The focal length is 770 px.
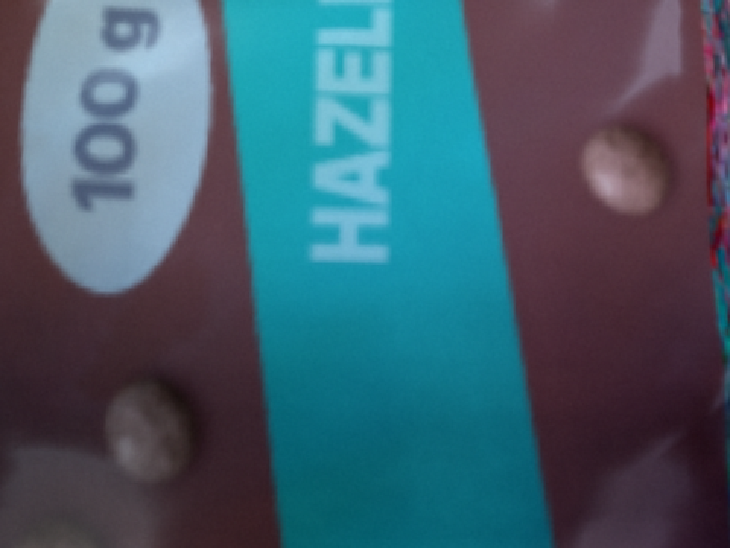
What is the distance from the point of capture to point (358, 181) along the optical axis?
7.7 centimetres

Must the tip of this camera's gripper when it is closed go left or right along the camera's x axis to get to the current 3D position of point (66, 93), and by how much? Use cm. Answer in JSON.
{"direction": "left", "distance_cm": 2.8}

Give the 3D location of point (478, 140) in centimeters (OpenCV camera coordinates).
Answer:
(1.1, -1.3, 7.8)

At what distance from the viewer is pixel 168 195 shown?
0.255 ft

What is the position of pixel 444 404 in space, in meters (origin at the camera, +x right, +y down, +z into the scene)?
(0.008, 0.012, 0.073)

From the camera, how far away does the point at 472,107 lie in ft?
0.258

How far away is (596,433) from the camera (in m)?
0.072

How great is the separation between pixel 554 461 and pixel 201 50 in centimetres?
5.4

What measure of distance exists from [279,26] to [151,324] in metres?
0.033

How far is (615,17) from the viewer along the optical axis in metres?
0.080

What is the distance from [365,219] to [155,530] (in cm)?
3.5

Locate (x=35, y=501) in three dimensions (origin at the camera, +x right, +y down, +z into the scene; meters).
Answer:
(-0.031, 0.021, 0.073)

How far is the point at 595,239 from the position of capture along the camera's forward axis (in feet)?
0.248

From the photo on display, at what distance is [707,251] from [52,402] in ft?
0.215

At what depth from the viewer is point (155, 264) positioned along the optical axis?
0.077m

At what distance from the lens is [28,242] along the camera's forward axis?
0.077m

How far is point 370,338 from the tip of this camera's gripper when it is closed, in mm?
13

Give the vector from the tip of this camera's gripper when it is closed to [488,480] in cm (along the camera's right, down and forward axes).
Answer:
(1.4, 0.4, -1.1)

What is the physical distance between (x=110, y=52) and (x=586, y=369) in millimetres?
57

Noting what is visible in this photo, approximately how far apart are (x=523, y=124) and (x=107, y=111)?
1.66 inches

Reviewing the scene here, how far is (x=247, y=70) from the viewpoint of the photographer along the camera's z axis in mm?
79
